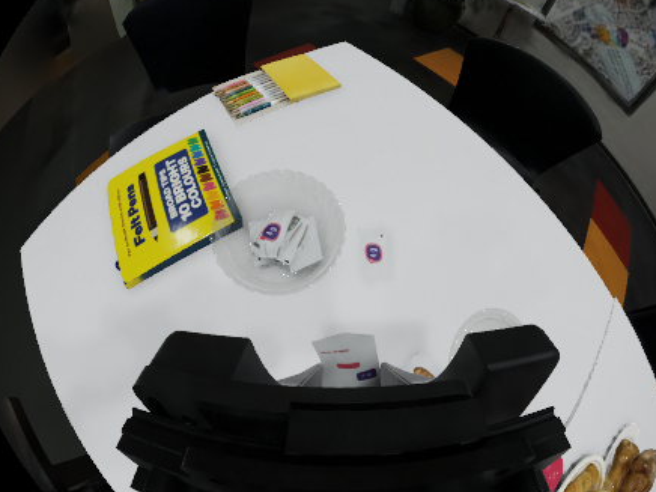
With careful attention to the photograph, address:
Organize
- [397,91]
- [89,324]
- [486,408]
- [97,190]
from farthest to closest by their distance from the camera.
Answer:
[397,91]
[97,190]
[89,324]
[486,408]

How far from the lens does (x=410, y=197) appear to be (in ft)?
1.08

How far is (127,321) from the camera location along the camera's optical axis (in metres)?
0.25

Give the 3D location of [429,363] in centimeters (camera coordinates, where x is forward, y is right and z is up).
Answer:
(25.5, 10.5, -12.4)

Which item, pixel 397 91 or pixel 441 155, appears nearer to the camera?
pixel 441 155

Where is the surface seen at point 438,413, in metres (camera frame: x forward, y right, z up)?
(0.033, 0.016, -0.025)

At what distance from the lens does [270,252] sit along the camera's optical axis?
27.3 cm

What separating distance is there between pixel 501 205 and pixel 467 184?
2.49 inches

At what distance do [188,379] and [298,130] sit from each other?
1.215 feet

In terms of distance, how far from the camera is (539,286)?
29.7 cm

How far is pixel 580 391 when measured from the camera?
0.24 metres

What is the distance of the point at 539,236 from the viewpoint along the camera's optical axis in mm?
326

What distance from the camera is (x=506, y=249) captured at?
1.029 ft

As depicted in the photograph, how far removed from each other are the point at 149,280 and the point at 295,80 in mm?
363

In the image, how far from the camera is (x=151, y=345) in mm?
243

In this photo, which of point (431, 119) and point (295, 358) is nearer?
point (295, 358)

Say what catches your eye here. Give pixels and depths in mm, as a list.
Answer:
- white sugar packet [301,226]: 282 mm
- clear bowl [249,194]: 272 mm
- yellow pencil pack [312,78]: 393 mm
- small packet [372,258]: 294 mm

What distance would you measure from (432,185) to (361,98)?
18.9 cm
